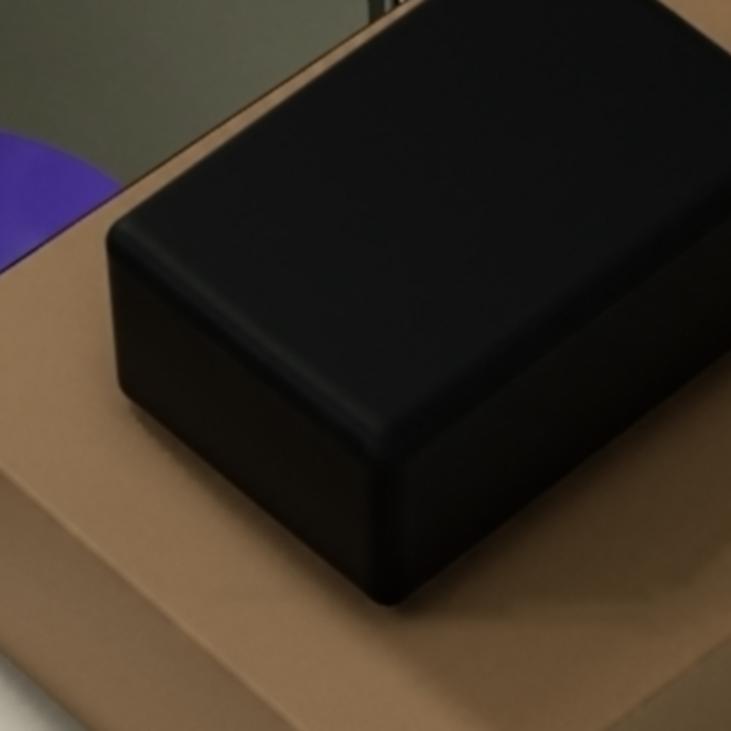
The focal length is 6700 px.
Estimate the camera's range to pixel column 433, row 512. Round it.
I'd estimate 1.9 meters.
What's the camera's distance to pixel column 594, row 474? Round it.
The camera is 1.9 meters from pixel column 594, row 474.
Tell me how far into the scene pixel column 0, row 654 sits, measured from the camera. Round it.
2.0 meters from the camera.
Can you tell how much farther the camera is from pixel column 156, row 103 than from pixel column 43, row 292? Round it.
About 2.3 meters further away.
From pixel column 43, row 292, how far is pixel column 675, row 156? Round it.
That's roughly 0.2 meters.
How long would a straight line from pixel column 433, row 512 to pixel column 156, row 103 be? Round it.
I get 2.4 meters.
